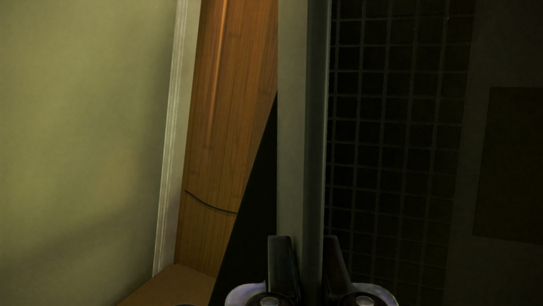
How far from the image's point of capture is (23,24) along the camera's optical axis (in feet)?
2.76

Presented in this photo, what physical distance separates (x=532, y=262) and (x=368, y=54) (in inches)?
7.57

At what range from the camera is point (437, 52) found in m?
0.27

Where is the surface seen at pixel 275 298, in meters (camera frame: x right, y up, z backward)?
(0.001, -0.034, -0.089)

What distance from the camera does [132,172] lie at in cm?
132.1

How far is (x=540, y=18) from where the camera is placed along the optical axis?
0.25 m

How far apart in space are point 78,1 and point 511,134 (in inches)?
39.87

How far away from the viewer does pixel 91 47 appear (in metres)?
1.03

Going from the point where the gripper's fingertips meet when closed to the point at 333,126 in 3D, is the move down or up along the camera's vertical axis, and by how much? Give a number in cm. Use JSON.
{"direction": "up", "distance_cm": 6.0}

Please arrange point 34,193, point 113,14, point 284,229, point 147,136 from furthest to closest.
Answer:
point 147,136
point 113,14
point 34,193
point 284,229

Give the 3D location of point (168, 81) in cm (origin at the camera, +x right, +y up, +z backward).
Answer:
(-37.3, 25.8, -138.2)

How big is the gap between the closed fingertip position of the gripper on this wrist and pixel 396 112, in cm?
18.9

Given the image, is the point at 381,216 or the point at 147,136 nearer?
the point at 381,216

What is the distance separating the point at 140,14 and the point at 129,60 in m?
0.14

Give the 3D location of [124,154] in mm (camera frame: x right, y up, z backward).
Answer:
(-483, -4, -1261)

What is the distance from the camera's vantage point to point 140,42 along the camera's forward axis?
119.8 cm

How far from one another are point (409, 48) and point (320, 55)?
0.707 ft

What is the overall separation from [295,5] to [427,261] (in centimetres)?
25.2

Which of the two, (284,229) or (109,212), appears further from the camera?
(109,212)

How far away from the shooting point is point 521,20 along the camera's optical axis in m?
0.25

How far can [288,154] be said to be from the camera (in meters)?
0.16

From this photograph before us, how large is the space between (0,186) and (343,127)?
90.1 centimetres

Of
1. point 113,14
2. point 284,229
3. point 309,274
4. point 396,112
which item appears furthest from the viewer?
point 113,14

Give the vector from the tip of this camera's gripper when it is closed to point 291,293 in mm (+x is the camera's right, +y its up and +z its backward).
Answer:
(-6, 3, 37)

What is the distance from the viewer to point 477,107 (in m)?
0.27

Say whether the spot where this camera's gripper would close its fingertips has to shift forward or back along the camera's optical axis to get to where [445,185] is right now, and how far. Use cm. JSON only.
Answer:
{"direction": "forward", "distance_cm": 15.3}

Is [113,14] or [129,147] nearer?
[113,14]
